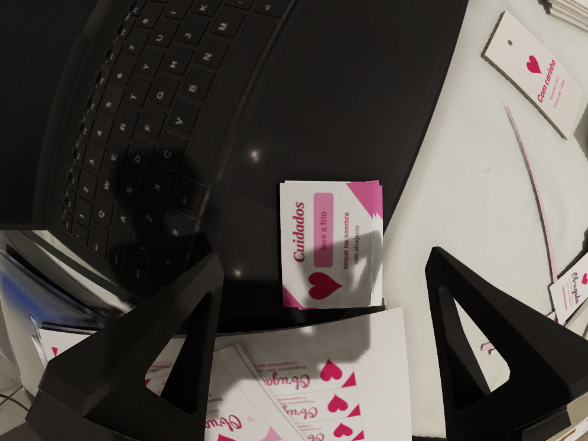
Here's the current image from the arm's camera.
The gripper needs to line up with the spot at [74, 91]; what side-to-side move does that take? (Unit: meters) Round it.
0.17 meters to the left
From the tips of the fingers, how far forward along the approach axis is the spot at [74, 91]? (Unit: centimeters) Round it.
~7 centimeters
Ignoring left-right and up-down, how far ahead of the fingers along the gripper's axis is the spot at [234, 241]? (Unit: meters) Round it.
~0.03 meters
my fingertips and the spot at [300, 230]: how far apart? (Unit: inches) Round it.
~1 inch
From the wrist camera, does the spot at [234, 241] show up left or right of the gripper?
left
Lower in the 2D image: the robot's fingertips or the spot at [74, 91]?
the robot's fingertips
